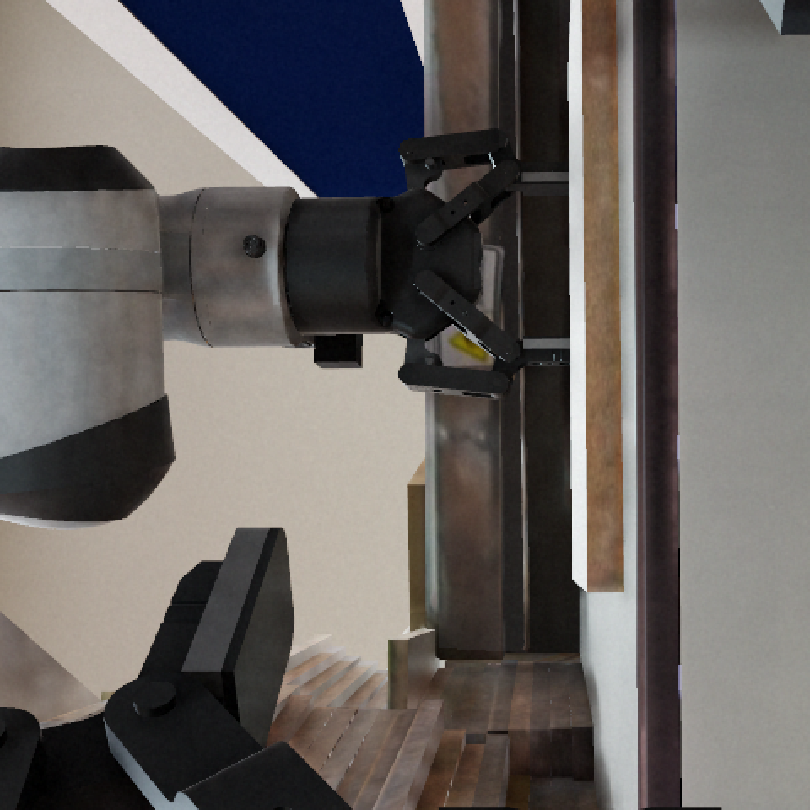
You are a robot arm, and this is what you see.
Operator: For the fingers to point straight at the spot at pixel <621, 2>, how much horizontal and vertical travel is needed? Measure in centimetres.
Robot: right 2.8, then up 4.8
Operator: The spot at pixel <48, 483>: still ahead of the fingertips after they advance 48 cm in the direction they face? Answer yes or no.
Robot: no
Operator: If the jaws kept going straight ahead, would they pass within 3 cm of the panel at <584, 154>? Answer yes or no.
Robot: yes
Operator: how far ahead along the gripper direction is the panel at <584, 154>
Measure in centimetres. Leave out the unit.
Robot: 25.4
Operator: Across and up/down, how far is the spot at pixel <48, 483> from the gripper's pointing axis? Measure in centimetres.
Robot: left 21.7, then down 16.6
